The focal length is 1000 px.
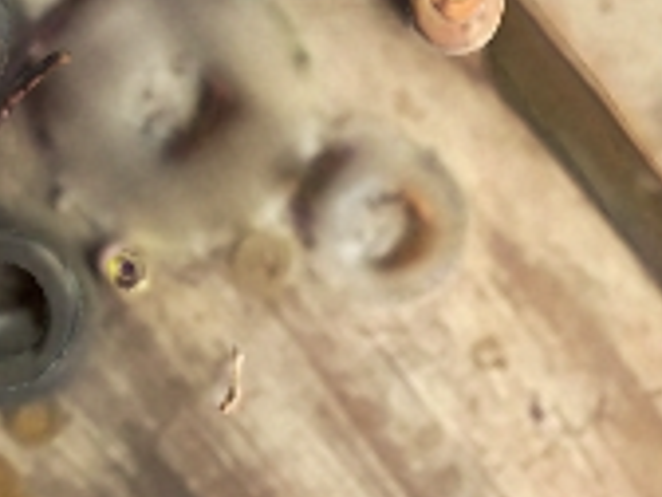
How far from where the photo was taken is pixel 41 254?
196 millimetres

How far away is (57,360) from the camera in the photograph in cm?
19.9

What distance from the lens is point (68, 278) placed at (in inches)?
7.76

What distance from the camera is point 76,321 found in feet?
0.654

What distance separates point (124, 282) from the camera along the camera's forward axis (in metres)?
0.199

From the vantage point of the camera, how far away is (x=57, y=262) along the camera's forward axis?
196 mm
